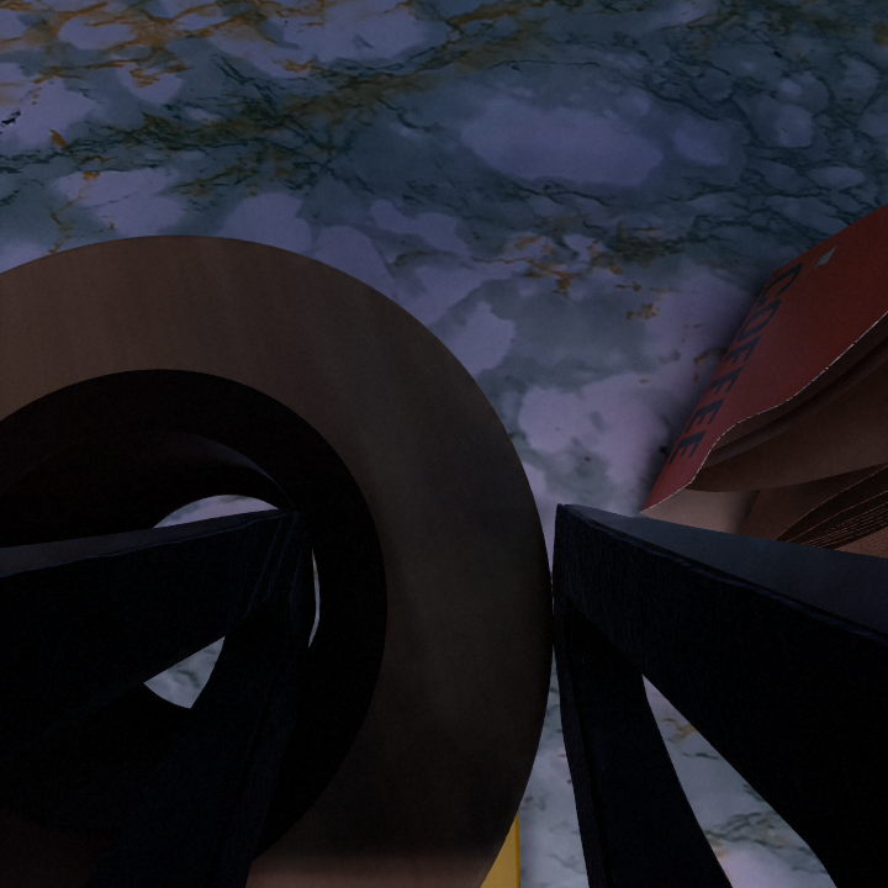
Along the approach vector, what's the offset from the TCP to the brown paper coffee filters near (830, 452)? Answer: 93 millimeters
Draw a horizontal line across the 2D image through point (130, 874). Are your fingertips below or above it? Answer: above
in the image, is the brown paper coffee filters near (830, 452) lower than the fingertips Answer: no
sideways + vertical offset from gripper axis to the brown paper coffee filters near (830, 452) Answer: 109 millimeters to the right; 18 millimeters down
